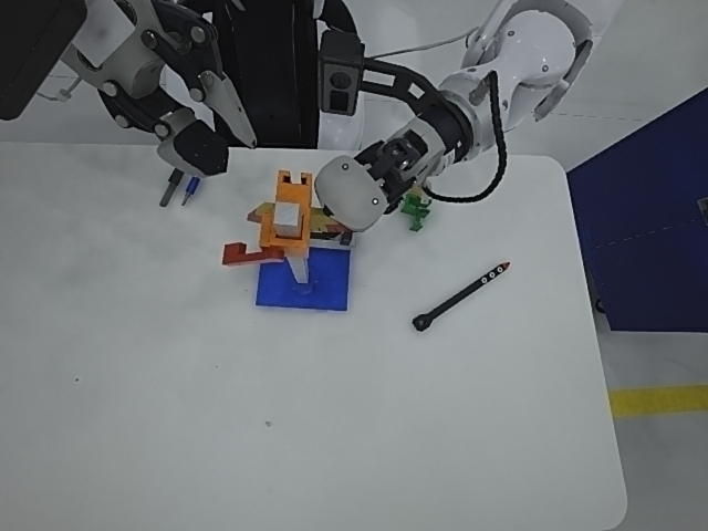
the orange block at (x=302, y=197)/the surface at (x=138, y=172) closer to camera = orange block at (x=302, y=197)
camera depth of the column at (x=283, y=221) (mm) = 171
the green bracket at (x=417, y=227) depth value (mm) = 474
